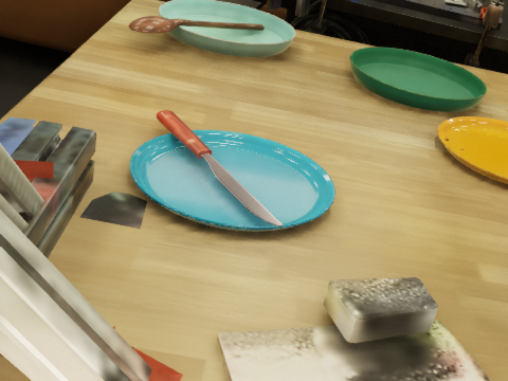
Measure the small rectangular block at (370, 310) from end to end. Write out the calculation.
Actual span ≈ 7.4 cm
Edges: (328, 312), (438, 308)
Span in the image = √((438 - 328)² + (312 - 308)²) = 110 px
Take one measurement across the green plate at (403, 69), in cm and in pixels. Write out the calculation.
Actual span ≈ 18.4 cm
Edges: (350, 63), (483, 96)
Span in the image = √((483 - 350)² + (96 - 63)²) = 137 px
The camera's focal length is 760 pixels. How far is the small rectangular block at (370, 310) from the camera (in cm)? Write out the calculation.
Distance = focal length · actual span / span in the image = 760 · 7.4 / 110 = 51.1 cm
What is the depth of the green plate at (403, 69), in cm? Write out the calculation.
Distance = focal length · actual span / span in the image = 760 · 18.4 / 137 = 102.1 cm
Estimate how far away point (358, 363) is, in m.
0.480
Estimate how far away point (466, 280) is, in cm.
60.4
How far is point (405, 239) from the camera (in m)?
0.643
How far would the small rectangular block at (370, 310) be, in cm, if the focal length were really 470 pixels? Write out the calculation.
Distance = focal length · actual span / span in the image = 470 · 7.4 / 110 = 31.6 cm
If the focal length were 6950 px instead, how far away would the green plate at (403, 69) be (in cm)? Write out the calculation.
Distance = focal length · actual span / span in the image = 6950 · 18.4 / 137 = 933.4 cm
